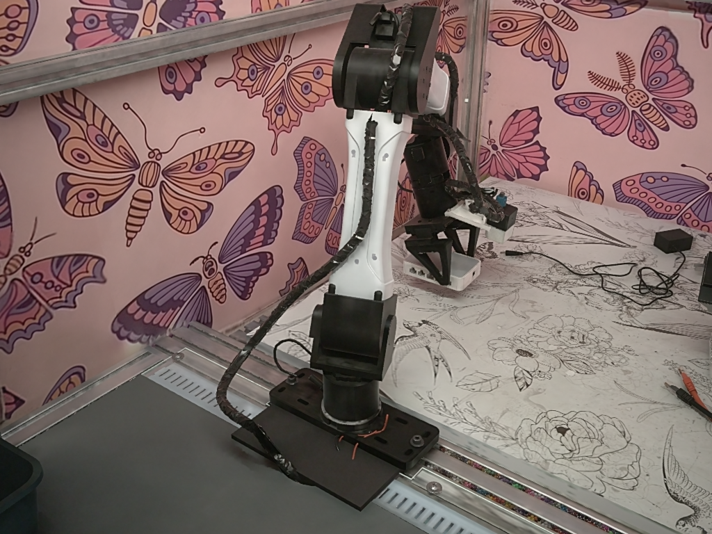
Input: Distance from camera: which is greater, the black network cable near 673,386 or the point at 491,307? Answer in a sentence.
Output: The point at 491,307 is further away.
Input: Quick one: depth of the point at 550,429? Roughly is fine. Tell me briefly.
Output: Looks like 0.89 m.
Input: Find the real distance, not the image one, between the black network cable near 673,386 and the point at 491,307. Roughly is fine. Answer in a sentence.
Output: That's roughly 0.28 m.
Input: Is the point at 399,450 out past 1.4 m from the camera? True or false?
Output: false
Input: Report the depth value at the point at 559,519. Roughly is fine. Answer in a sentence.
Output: Its depth is about 0.77 m.
